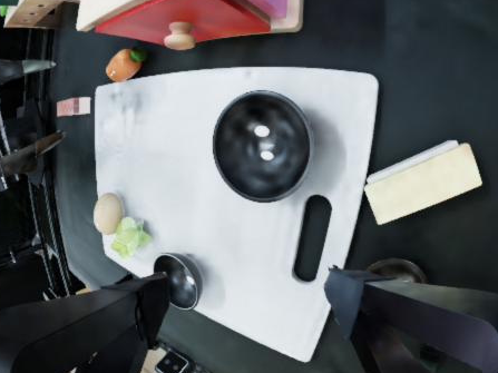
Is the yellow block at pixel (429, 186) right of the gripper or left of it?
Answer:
right
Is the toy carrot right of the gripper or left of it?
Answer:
left
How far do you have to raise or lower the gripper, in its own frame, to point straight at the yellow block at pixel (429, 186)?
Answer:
up: 33 mm
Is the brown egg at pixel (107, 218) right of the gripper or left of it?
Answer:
left
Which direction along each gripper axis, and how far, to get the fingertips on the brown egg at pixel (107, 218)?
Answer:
left: 166 mm / down: 48 mm / forward: 208 mm
